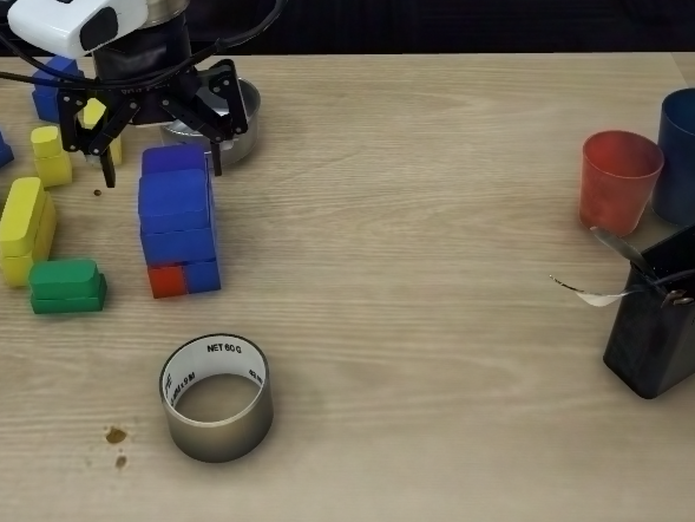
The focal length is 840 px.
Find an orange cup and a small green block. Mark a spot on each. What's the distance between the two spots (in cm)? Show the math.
Orange cup: pixel (607, 194), depth ≈ 79.1 cm
Small green block: pixel (59, 282), depth ≈ 75.4 cm
Offset across the image ≈ 50.9 cm
Depth offset = 79.1 - 75.4 = 3.7 cm
Total distance = sqrt(offset across the image^2 + depth offset^2) = sqrt(50.9^2 + 3.7^2) = 51.0 cm
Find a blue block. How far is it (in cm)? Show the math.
Position in the image: (174, 234)
Edge pixels: (171, 171), (180, 262)
Apparent size = sqrt((180 - 171)^2 + (262 - 171)^2) = 91 px
True size ≈ 8.3 cm
Distance from the camera = focal length * true size / apparent size = 840 * 8.3 / 91 = 76.6 cm
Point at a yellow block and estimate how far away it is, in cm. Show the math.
Position in the image: (23, 227)
Edge pixels: (12, 286), (38, 178)
Apparent size = sqrt((38 - 12)^2 + (286 - 178)^2) = 111 px
True size ≈ 10.9 cm
Distance from the camera = focal length * true size / apparent size = 840 * 10.9 / 111 = 82.5 cm
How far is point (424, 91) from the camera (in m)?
1.039
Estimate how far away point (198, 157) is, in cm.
81.5
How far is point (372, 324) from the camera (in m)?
0.756
